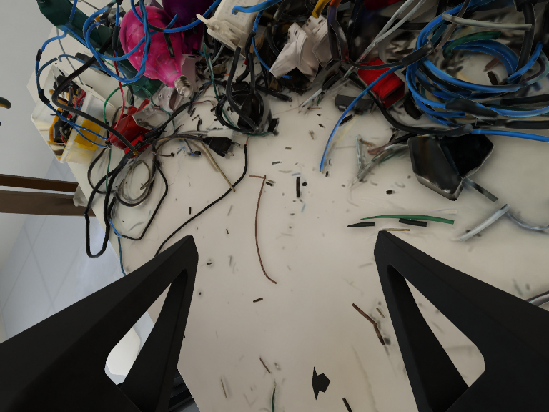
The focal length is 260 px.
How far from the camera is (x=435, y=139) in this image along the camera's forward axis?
196 millimetres

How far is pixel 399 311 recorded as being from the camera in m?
0.096

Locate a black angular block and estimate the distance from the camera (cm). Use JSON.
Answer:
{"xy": [436, 174], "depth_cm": 19.7}

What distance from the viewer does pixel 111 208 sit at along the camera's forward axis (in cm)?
45.1

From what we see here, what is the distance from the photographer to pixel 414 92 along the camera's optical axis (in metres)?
0.200

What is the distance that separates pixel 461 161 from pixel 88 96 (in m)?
0.582

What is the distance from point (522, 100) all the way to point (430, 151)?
0.229 ft

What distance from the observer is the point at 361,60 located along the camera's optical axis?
23.8 centimetres

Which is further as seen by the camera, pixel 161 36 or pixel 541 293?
pixel 161 36

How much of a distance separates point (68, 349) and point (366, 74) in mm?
280

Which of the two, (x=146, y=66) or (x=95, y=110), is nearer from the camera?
(x=146, y=66)

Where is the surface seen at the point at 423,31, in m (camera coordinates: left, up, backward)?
(-0.115, 0.134, -0.197)

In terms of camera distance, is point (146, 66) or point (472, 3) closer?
point (472, 3)

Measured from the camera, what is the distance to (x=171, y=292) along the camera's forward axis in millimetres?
103

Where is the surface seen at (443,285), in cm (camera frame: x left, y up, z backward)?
(-4.6, -2.2, -7.0)

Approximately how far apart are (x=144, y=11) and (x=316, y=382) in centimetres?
45.7

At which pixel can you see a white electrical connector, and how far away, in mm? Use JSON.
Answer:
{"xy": [300, 53], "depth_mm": 247}

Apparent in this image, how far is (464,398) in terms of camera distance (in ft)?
0.212

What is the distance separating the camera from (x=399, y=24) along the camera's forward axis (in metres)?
0.215
